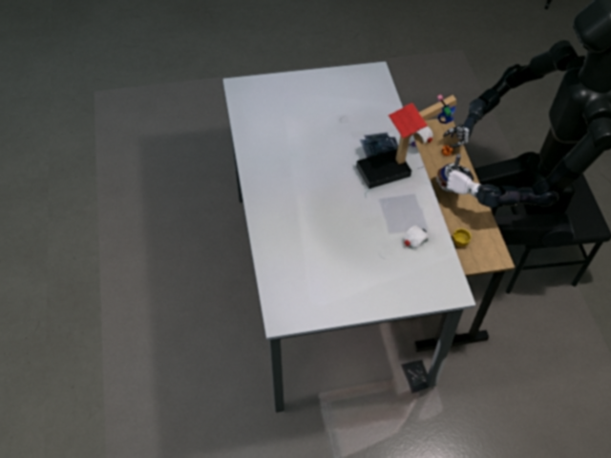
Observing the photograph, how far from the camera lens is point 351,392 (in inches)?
124.87

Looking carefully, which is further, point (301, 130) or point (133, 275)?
point (133, 275)

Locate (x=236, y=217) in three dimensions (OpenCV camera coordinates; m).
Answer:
(-0.360, -0.062, 3.736)

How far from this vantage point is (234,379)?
3.201 m

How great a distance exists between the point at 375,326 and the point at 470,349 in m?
0.448

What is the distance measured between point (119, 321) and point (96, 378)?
294mm

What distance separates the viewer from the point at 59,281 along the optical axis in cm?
348.5

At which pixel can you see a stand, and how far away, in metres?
(396, 171), 2.888 metres

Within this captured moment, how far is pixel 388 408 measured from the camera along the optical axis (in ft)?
10.268

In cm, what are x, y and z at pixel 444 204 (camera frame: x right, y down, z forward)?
(57.6, -10.1, 295.8)

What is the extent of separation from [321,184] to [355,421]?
104.3 cm

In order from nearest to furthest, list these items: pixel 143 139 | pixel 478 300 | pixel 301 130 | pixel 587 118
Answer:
pixel 587 118 < pixel 301 130 < pixel 478 300 < pixel 143 139

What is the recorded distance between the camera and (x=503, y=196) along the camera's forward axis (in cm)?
273.2

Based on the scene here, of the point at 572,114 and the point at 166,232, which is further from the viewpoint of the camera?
the point at 166,232

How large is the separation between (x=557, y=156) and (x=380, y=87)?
2.749 ft

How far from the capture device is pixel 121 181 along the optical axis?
3863 millimetres

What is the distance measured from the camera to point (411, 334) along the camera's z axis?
3.348 metres

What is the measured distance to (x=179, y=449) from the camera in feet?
9.873
